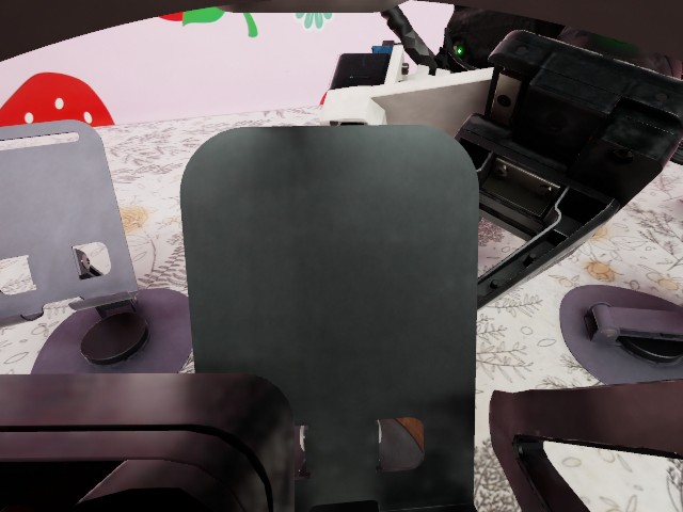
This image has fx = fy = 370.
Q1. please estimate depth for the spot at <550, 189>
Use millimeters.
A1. The camera is 140 millimeters from the spot at <550, 189>.

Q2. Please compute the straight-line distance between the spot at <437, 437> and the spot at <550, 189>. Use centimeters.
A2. About 10.3 centimeters, straight-line.

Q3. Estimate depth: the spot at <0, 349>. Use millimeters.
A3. Looks like 205 millimeters.

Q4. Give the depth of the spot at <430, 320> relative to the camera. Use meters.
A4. Around 0.089 meters.

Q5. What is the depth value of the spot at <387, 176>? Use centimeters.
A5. Maybe 8.3 centimeters.

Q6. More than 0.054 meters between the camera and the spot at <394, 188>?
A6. Yep.

